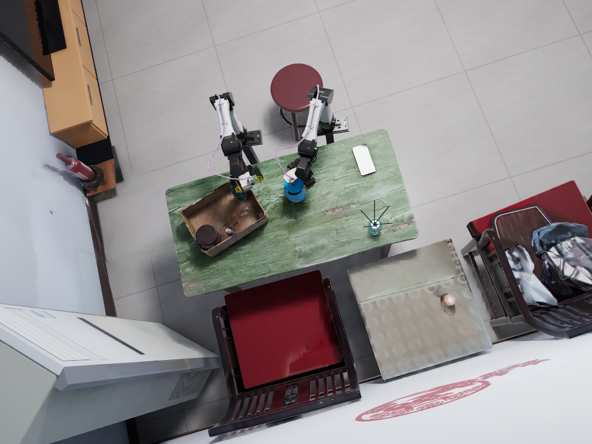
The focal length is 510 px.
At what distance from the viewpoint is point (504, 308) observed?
2.741 metres

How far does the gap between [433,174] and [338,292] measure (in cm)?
98.8

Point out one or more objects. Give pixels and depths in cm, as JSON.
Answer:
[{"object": "stool", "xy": [293, 83], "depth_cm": 309.4}, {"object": "side table", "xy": [414, 297], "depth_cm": 256.1}, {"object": "red armchair seat", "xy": [291, 340], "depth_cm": 270.3}]

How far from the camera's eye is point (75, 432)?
1.773 m

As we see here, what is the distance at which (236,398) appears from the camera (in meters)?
2.498

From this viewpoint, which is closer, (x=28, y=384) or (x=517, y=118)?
(x=28, y=384)

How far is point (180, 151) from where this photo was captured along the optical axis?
11.722 ft

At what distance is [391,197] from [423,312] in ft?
1.954

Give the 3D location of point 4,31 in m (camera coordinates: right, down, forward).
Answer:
(-1.582, -1.033, 2.763)

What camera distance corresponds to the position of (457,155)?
3.330m

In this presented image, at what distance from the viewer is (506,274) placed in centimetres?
248.0

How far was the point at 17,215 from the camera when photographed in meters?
2.616

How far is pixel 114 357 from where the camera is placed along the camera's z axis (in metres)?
1.880

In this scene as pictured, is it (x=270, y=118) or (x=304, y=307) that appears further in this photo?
(x=270, y=118)

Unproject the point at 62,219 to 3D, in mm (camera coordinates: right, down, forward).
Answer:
(-1403, -12, 3063)

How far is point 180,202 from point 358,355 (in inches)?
55.67

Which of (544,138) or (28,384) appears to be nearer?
(28,384)

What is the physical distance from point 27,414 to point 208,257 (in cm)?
121.0
